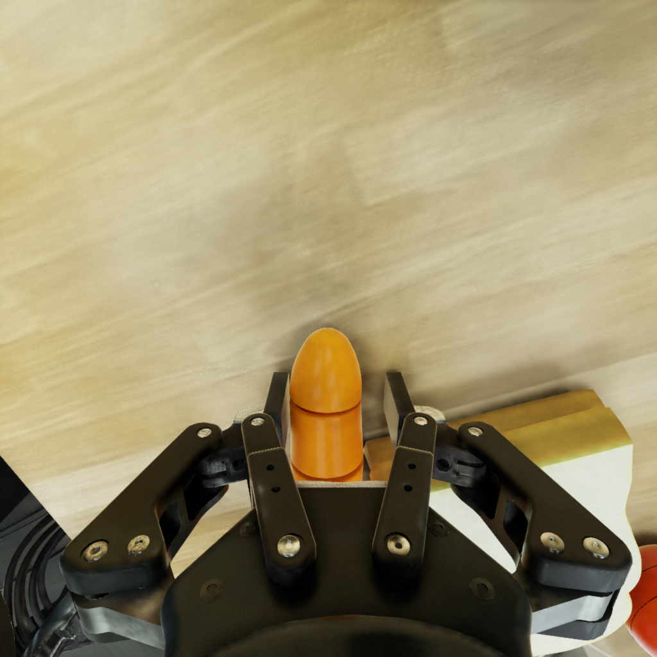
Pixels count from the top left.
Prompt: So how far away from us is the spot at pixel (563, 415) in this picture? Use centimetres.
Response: 17.9 centimetres

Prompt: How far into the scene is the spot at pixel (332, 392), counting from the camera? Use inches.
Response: 6.2 inches

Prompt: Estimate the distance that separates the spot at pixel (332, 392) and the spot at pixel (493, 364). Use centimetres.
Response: 8.3 centimetres

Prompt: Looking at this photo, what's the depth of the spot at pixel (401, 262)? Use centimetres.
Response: 16.7 centimetres

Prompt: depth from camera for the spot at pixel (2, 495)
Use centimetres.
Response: 40.3 centimetres

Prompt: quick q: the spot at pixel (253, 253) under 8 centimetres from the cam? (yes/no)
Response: no

